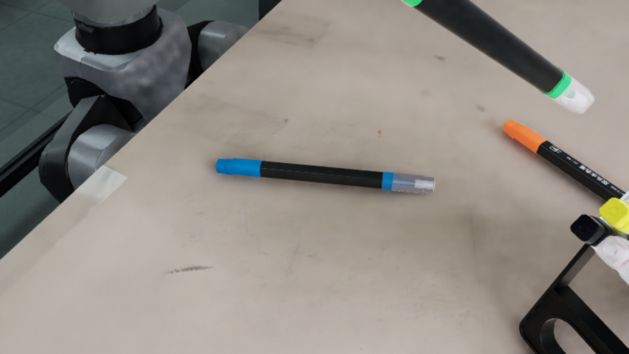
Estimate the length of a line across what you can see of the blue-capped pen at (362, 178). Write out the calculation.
Real span ≈ 14.1 cm
Opposite edges: (231, 166), (434, 185)
Span in the image = sqrt((434 - 231)^2 + (185 - 166)^2) = 204 px
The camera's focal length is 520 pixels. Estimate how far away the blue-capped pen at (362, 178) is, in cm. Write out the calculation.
Distance from the camera = focal length * real span / span in the image = 520 * 14.1 / 204 = 35.9 cm
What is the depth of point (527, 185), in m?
0.364
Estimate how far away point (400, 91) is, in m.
0.444
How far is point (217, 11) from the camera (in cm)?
216.8
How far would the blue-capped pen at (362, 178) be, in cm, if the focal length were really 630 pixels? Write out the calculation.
Distance from the camera = focal length * real span / span in the image = 630 * 14.1 / 204 = 43.5 cm
